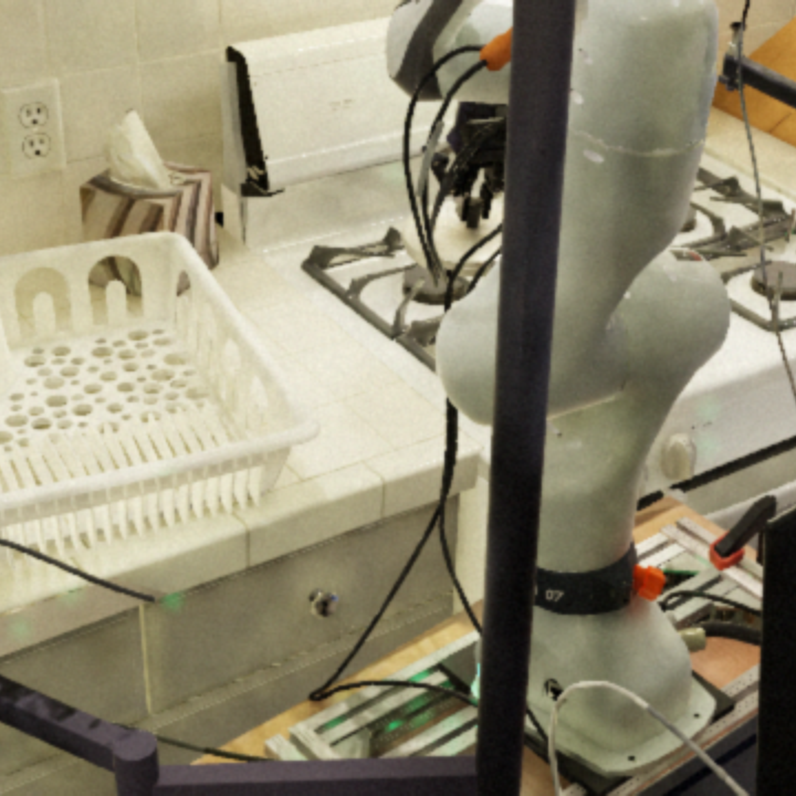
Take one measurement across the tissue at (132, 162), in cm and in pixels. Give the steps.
Physical size ≈ 8.2 cm
Endpoints: (112, 122), (145, 187)
Apparent size = √((145 − 112)² + (187 − 122)²) = 73 px
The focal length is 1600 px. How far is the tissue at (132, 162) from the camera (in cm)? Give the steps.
Depth = focal length × physical size / apparent size = 1600 × 8.2 / 73 = 179.7 cm
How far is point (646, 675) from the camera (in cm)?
132.1
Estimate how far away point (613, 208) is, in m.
1.121
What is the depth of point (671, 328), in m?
1.233
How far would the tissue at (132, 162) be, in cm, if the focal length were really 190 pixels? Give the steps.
Depth = focal length × physical size / apparent size = 190 × 8.2 / 73 = 21.3 cm
